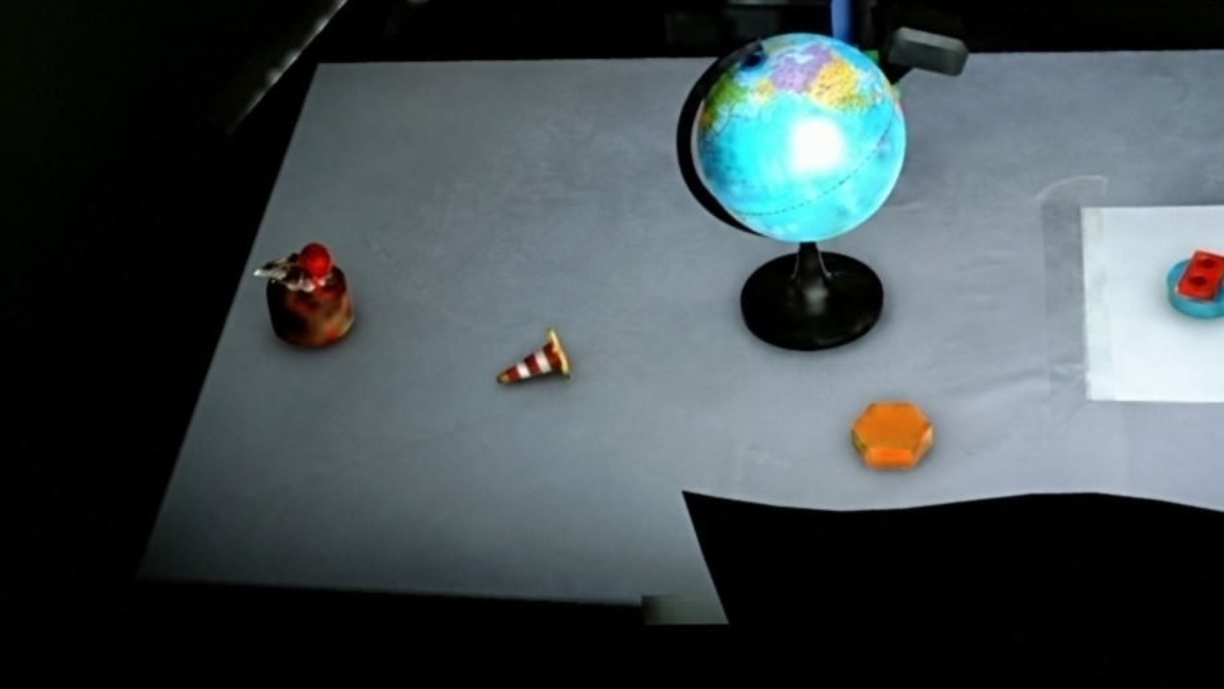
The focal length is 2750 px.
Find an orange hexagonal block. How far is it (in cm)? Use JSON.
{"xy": [900, 428], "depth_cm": 179.4}
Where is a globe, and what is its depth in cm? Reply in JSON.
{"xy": [833, 154], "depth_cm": 178.0}
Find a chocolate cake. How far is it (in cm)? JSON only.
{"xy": [323, 294], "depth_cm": 191.9}
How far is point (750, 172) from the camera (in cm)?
179.1
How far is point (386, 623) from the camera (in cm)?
174.6
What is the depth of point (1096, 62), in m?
2.144
